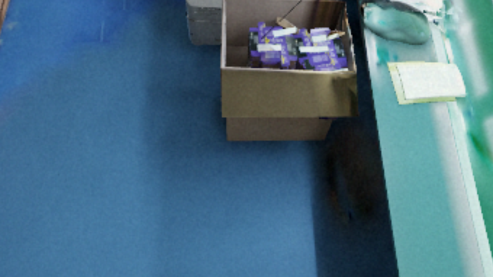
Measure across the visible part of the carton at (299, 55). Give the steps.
Actual size: about 58.3 cm
Endpoints: (220, 55), (353, 55)
Size in pixels = 353 - 220 = 133 px
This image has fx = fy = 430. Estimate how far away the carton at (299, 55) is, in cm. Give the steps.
Depth = focal length * actual size / size in pixels = 430 * 58.3 / 133 = 188.5 cm
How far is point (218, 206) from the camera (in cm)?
216.3
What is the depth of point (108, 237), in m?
2.03
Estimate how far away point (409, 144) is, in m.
1.59
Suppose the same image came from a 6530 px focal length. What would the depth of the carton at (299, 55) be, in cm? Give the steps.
Depth = focal length * actual size / size in pixels = 6530 * 58.3 / 133 = 2862.4 cm
